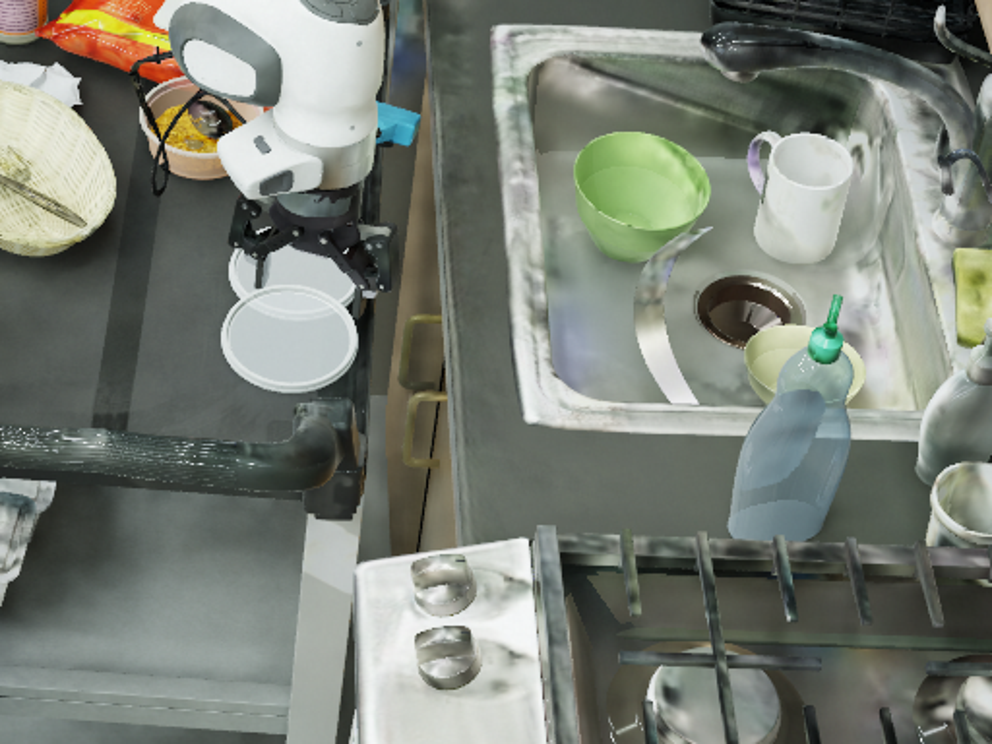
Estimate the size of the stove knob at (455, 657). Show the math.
True span ≈ 5.0 cm
Endpoints: (414, 657), (482, 657)
Span in the image = 482 − 414 = 68 px
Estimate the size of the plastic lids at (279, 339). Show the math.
True span ≈ 12.1 cm
Endpoints: (220, 339), (358, 339)
Span in the image = 358 − 220 = 138 px
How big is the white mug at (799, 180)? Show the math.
True span ≈ 13.0 cm
Endpoints: (796, 265), (802, 133)
Span in the image = √((802 − 796)² + (265 − 133)²) = 132 px
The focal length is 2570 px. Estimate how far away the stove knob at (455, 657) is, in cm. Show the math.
Distance = focal length × true span / span in the image = 2570 × 5.0 / 68 = 189.0 cm
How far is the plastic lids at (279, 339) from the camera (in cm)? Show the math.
Distance = focal length × true span / span in the image = 2570 × 12.1 / 138 = 225.3 cm
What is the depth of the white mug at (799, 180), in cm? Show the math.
Distance = focal length × true span / span in the image = 2570 × 13.0 / 132 = 253.1 cm
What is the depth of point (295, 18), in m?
2.052
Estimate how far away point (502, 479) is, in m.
2.143
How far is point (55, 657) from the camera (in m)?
2.421
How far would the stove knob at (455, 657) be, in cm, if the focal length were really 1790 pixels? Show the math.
Distance = focal length × true span / span in the image = 1790 × 5.0 / 68 = 131.6 cm
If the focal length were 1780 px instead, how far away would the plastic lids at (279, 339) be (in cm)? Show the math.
Distance = focal length × true span / span in the image = 1780 × 12.1 / 138 = 156.1 cm
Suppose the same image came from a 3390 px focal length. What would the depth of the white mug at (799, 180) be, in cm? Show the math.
Distance = focal length × true span / span in the image = 3390 × 13.0 / 132 = 333.9 cm
